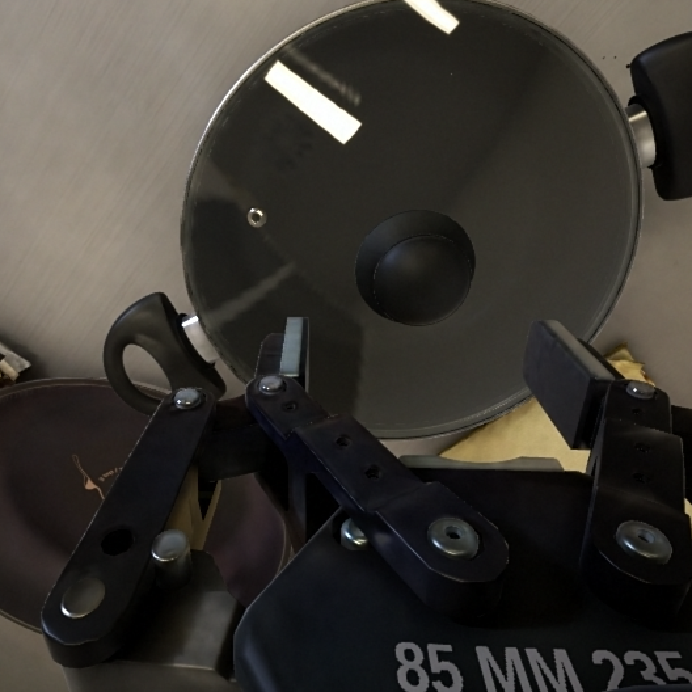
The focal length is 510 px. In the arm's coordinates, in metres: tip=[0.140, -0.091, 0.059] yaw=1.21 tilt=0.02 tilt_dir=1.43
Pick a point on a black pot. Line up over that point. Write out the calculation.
Black pot: at (670, 63)
Where the gripper would land: (384, 265)
Error right in the picture ≈ 0.137 m
Error up in the picture ≈ 0.087 m
Picture right, in the arm's axes = (cos(yaw), sin(yaw)) = (cos(1.21), sin(1.21)) = (0.353, 0.936)
Picture up, in the arm's axes = (-sin(yaw), cos(yaw)) = (-0.936, 0.353)
Move = error right × picture right + error up × picture up = 0.137 × (0.353, 0.936) + 0.087 × (-0.936, 0.353) = (-0.033, 0.159) m
New position = tip + move = (0.140, -0.091) + (-0.033, 0.159) = (0.107, 0.068) m
Length of the move = √((-0.033)² + 0.159²) = 0.162 m
Lined up before moving (within 0.02 m)? 0.162 ≥ 0.02, so no
